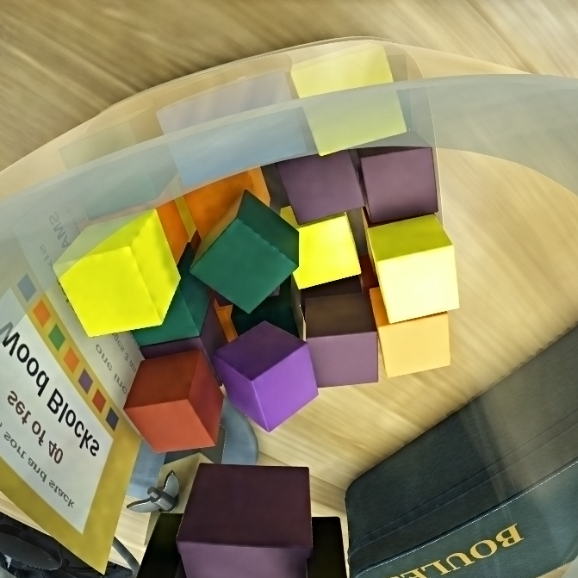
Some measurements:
Does pointing the jaws straight at the purple block located at 264,365 require an upward or a downward shift in the gripper camera image?
Answer: Up.
What's the move from fingertips to the plum block located at 332,351, per gripper axis (centimetres)?
Answer: Right by 2.2 centimetres, up by 1.5 centimetres, forward by 7.9 centimetres.
What's the lateral misalignment of the green block located at 237,264 relative to the jaws (centimetres)?
Answer: Left by 0.9 centimetres.
How far should the hand move laterally to line up with the yellow block located at 407,283 (centimetres)?
Answer: Right by 4.5 centimetres.
What distance is the light orange block located at 419,348 from the robot's fingertips (centimetres)?
Answer: Approximately 9.6 centimetres.
